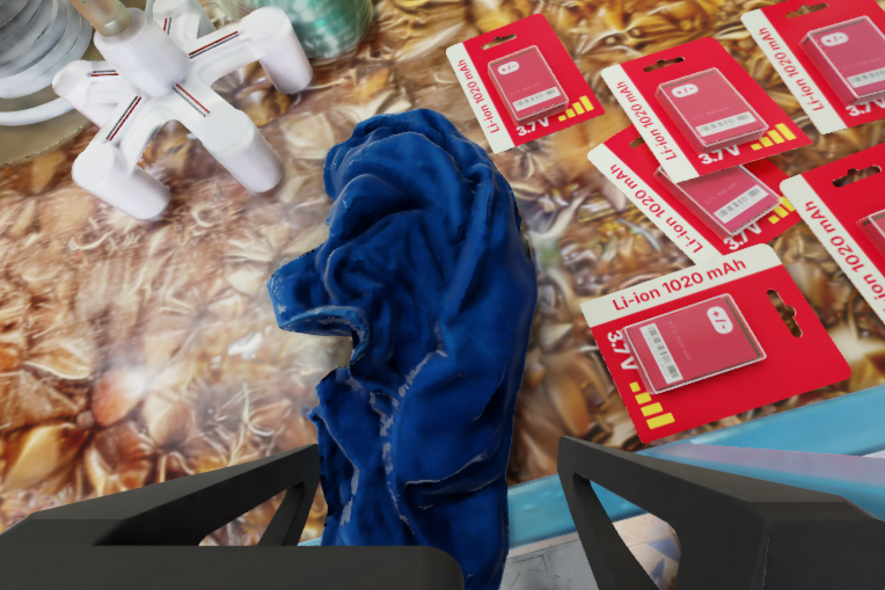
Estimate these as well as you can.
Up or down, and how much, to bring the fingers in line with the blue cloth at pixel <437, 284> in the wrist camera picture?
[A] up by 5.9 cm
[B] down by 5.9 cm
A
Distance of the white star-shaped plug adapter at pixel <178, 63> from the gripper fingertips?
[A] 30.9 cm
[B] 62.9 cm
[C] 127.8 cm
A
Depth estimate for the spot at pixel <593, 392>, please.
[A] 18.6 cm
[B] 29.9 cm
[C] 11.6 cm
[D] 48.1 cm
A
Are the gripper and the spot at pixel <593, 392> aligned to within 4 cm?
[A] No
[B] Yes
A
